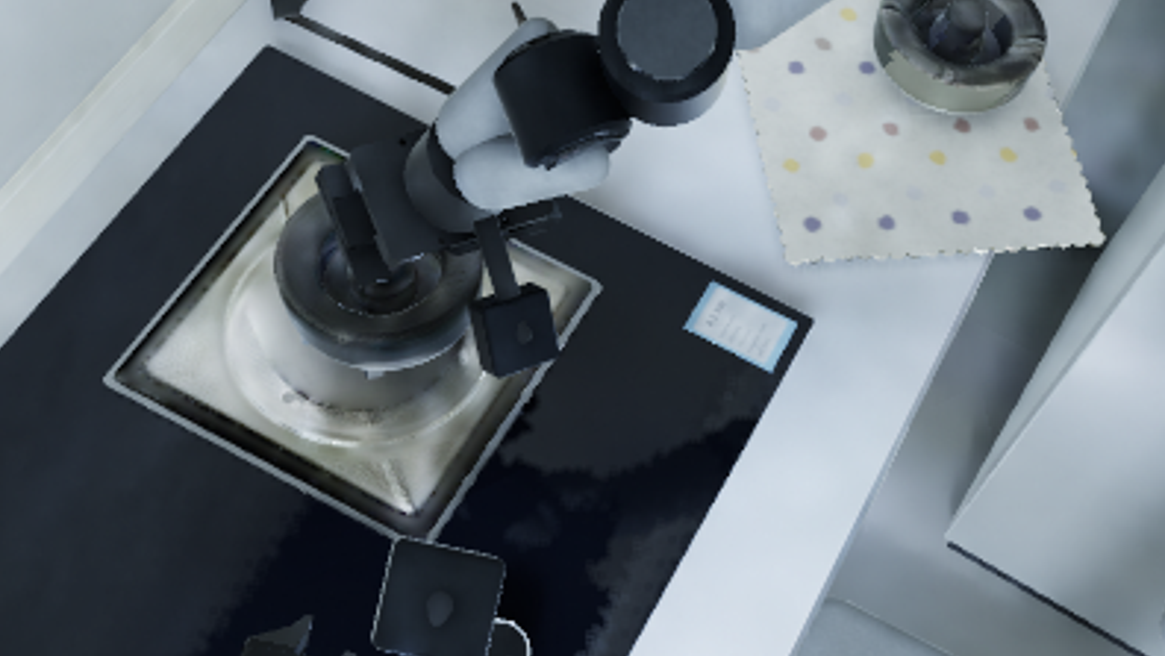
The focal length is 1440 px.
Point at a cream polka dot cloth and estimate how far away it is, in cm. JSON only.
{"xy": [848, 204], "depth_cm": 102.0}
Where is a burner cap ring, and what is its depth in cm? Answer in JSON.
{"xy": [957, 45], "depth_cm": 105.5}
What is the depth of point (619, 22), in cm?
65.9
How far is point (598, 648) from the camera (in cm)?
84.9
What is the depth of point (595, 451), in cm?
90.3
